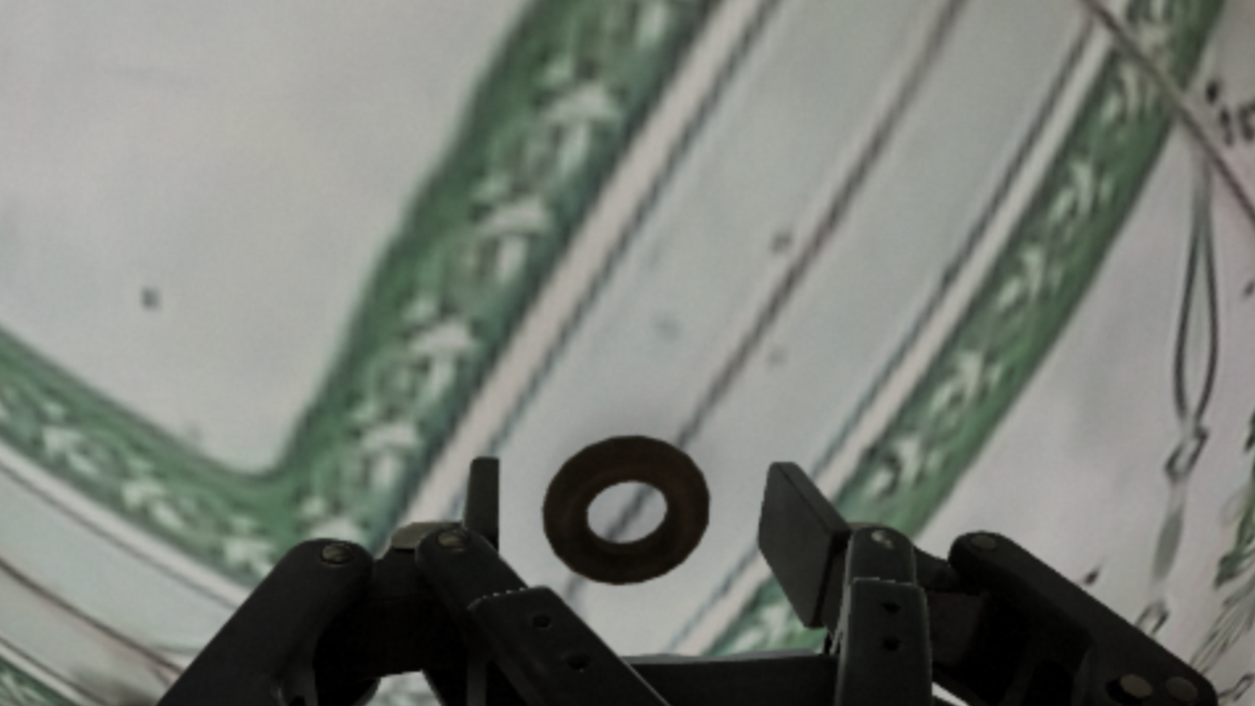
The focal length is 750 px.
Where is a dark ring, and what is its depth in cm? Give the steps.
Position in the image: (673, 547)
Edge pixels: (541, 510), (708, 510)
Size in pixels = 708 − 541 = 167 px
Physical size ≈ 3.9 cm
Distance from the camera = focal length × physical size ÷ size in pixels = 750 × 3.9 ÷ 167 = 17.5 cm
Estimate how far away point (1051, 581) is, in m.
0.097
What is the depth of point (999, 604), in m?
0.112
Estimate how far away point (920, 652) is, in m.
0.079
